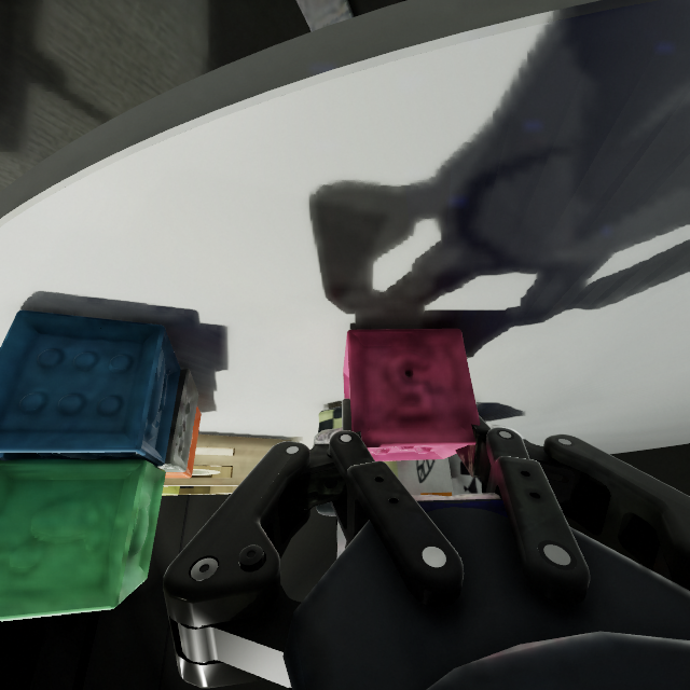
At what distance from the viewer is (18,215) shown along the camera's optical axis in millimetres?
91

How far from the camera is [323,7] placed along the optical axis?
1.912 ft

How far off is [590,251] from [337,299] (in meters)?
0.089

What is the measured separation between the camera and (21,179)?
0.313 ft

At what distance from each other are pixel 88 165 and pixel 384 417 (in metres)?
0.121

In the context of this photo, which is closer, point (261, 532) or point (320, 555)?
point (261, 532)

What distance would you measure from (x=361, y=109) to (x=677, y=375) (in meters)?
0.296

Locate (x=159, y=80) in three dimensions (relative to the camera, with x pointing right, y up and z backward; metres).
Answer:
(-0.385, 0.548, -0.687)

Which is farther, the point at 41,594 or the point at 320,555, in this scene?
the point at 320,555

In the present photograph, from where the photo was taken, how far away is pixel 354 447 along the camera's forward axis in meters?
0.115

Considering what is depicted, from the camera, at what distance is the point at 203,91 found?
0.239ft

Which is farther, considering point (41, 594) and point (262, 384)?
point (262, 384)

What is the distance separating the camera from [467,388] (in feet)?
0.463

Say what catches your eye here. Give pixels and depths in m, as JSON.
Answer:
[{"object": "pink block", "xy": [413, 369], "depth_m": 0.147}]

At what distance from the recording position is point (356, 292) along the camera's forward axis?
13.0 cm

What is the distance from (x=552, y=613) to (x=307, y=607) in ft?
0.153

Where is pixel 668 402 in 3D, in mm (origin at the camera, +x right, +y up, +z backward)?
(301, -54, -308)

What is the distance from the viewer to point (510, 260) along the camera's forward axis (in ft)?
0.377
